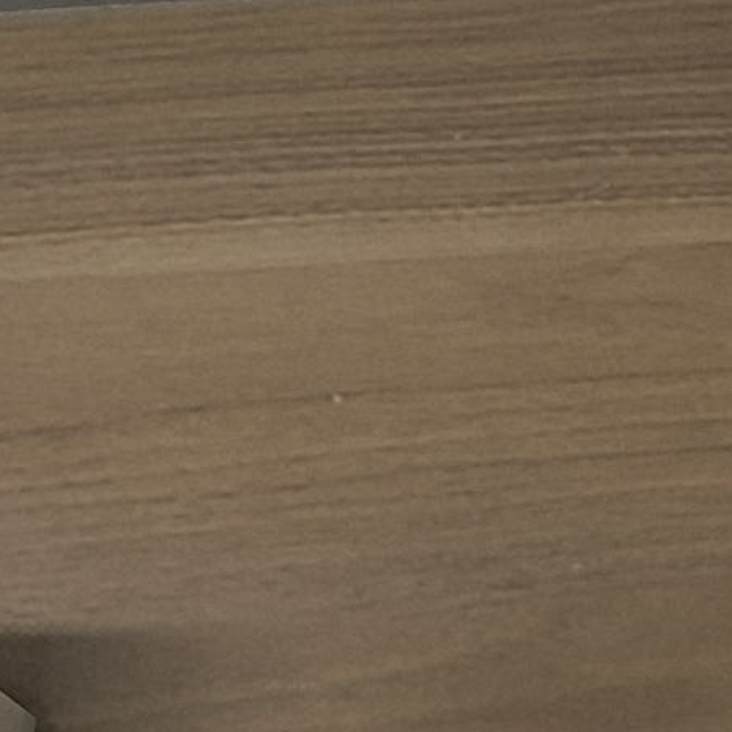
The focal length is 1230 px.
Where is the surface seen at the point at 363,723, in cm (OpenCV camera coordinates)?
(0.0, 6.7, 22.8)

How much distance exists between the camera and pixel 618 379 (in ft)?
0.853

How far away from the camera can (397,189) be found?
0.284 m

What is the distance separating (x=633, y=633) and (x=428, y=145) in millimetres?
122

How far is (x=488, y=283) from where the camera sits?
0.891 ft

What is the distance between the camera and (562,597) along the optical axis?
0.238 meters

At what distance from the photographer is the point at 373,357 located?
264 millimetres

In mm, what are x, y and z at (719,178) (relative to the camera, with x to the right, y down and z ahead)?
(82, -43, 284)

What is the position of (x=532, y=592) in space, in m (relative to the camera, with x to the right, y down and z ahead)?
(0.033, 0.045, 0.239)

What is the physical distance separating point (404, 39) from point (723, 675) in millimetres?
167

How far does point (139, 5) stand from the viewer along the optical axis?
1.016 feet

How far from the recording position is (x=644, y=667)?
0.231 meters

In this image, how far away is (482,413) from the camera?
257mm

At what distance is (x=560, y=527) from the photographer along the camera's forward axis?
24.5 cm
